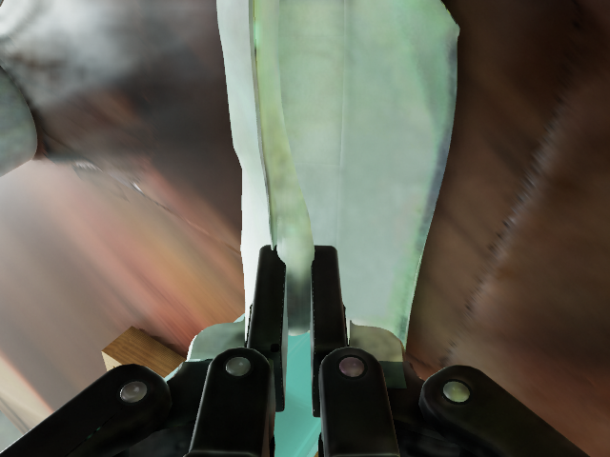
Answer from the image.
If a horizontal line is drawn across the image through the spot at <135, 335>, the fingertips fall above it.
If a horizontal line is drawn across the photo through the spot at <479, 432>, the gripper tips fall above it.
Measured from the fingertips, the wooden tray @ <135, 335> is 25.3 cm away.
